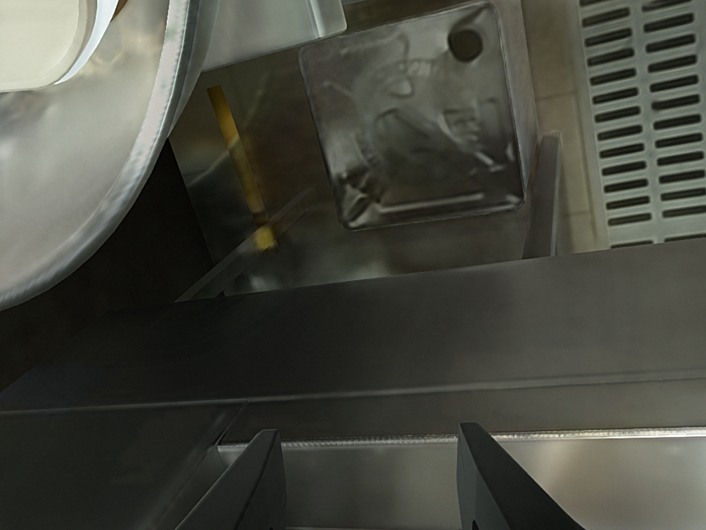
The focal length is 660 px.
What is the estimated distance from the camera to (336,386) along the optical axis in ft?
1.591

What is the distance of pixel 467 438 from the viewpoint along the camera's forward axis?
9.7cm

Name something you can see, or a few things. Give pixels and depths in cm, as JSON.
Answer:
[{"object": "rectangular metal container", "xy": [431, 153], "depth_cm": 78.9}]

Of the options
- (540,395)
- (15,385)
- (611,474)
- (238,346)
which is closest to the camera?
(611,474)

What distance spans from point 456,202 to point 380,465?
1.472 ft

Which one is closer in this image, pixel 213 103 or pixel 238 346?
pixel 238 346

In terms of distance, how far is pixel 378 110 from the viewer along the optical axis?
787mm

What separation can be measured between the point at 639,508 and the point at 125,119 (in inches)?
13.48

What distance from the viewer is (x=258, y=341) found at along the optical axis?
59.5cm

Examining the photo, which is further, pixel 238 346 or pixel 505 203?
pixel 505 203

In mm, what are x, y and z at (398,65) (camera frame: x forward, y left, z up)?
(759, -53, 230)

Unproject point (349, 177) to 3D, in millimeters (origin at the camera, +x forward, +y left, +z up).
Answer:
(832, 5, 110)

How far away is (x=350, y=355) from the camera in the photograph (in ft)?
1.723

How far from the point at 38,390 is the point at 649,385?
527mm

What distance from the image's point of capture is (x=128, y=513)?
406 millimetres

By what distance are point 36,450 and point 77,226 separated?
13.67 inches

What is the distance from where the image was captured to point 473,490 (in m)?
0.091

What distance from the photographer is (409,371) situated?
478mm
